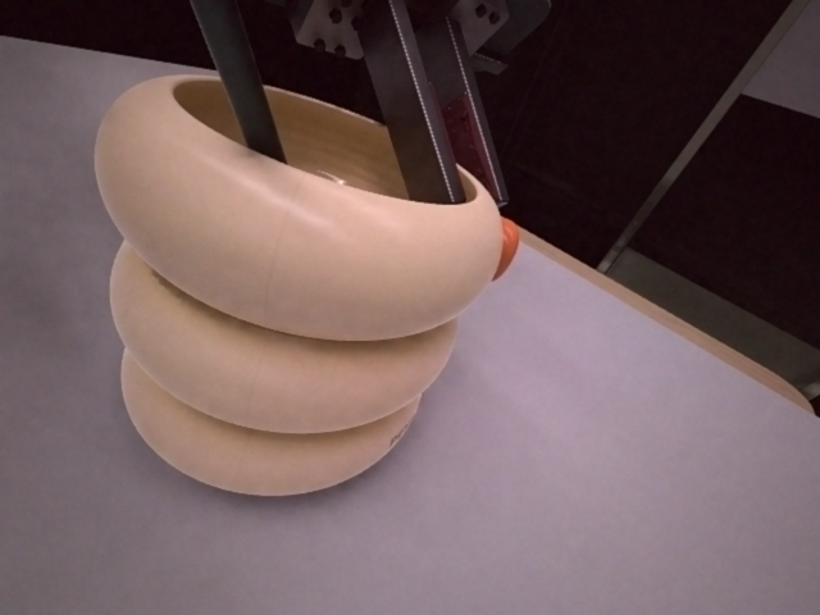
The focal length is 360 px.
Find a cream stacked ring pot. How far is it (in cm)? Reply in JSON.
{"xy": [276, 388], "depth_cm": 7.7}
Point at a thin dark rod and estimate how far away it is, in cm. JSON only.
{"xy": [241, 63], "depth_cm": 4.8}
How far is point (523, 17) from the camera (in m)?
0.16
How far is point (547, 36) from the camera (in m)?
1.24
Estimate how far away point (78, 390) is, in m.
0.12
